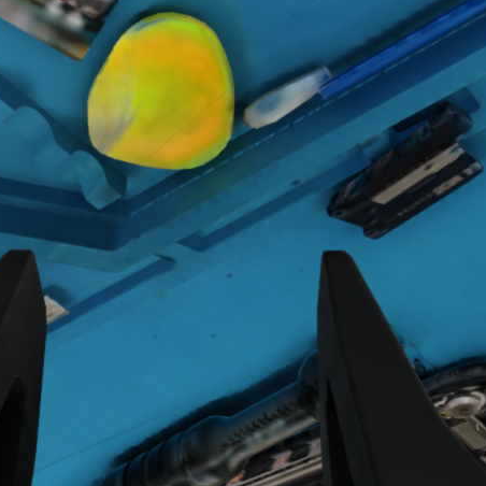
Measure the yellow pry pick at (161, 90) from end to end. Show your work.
Real size ≈ 2.1 cm
Endpoints: (90, 90), (234, 90)
Apparent size = 234 - 90 = 144 px
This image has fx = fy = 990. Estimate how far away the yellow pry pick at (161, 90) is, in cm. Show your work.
Depth = focal length · real size / apparent size = 990 · 2.1 / 144 = 14.4 cm
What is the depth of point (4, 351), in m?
0.11
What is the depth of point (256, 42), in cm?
14.6
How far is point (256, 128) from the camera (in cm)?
15.7
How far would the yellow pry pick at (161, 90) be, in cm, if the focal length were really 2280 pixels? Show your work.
Depth = focal length · real size / apparent size = 2280 · 2.1 / 144 = 33.2 cm
